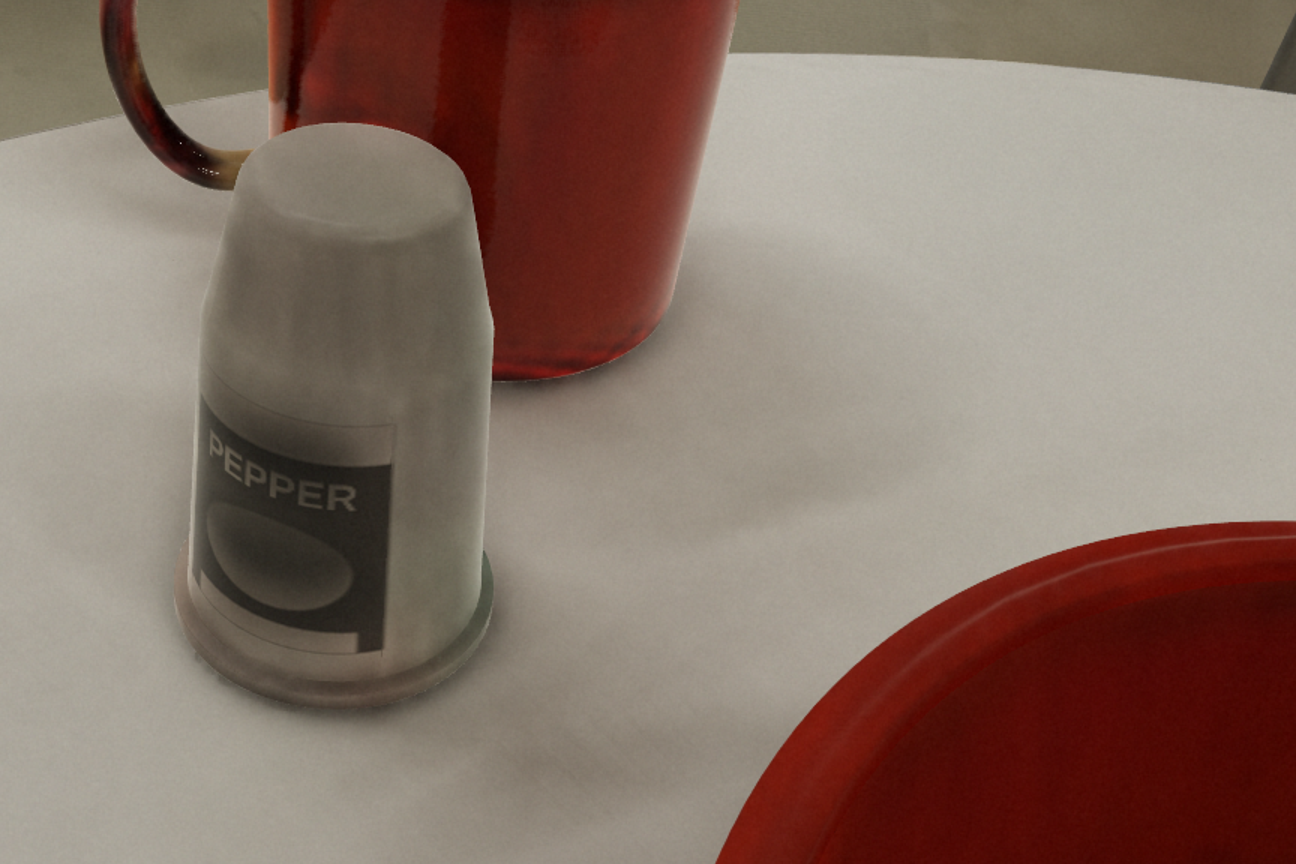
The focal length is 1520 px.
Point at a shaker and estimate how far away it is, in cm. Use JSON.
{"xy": [387, 380], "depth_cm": 18.1}
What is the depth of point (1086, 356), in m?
0.302
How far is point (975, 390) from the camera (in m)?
0.288
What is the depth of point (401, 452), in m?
0.188
